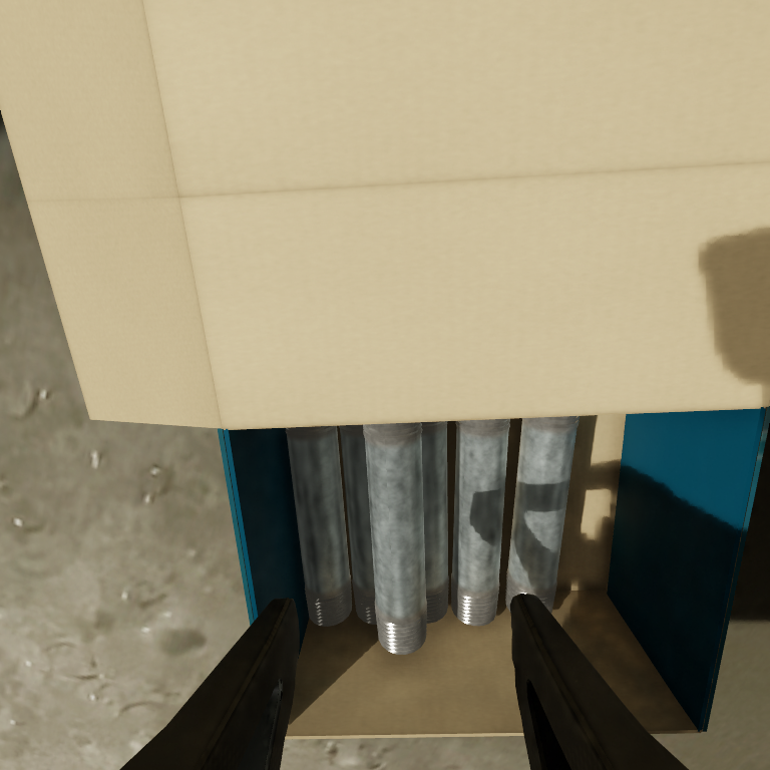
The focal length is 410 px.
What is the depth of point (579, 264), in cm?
9.2
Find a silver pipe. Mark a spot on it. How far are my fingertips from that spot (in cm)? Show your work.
Where the fingertips would meet: at (403, 613), depth: about 9.4 cm
Silver pipe: at (333, 610), depth: about 16.9 cm
Forward = object depth - fingertip depth = 16.9 - 9.4 = 7.5 cm
Right of the fingertips: about -2.5 cm
Down from the fingertips: about 4.0 cm
Straight-line distance = sqrt(forward^2 + right^2 + down^2) = sqrt(7.5^2 + (-2.5)^2 + 4.0^2) = 8.9 cm
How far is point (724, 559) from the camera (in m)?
0.115
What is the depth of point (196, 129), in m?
0.085
